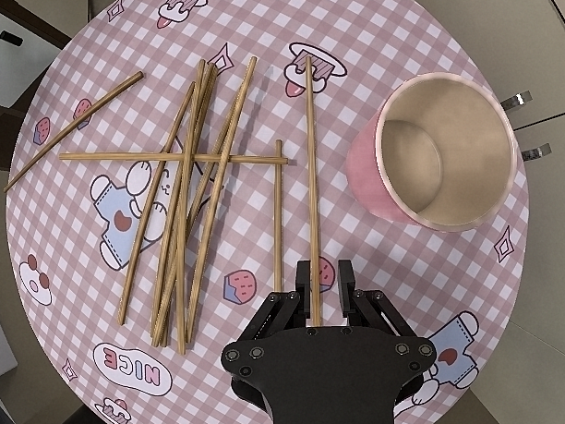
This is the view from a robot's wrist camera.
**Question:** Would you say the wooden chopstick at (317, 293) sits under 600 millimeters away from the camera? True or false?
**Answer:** True.

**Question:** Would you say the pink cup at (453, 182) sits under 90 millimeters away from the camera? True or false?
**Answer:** False.

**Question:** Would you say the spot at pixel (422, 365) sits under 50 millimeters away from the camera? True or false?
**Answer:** False.

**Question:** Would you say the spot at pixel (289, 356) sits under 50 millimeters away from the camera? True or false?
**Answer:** False.

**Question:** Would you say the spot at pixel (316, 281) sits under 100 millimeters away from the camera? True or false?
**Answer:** False.

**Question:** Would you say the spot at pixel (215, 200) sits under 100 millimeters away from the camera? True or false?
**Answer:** False.

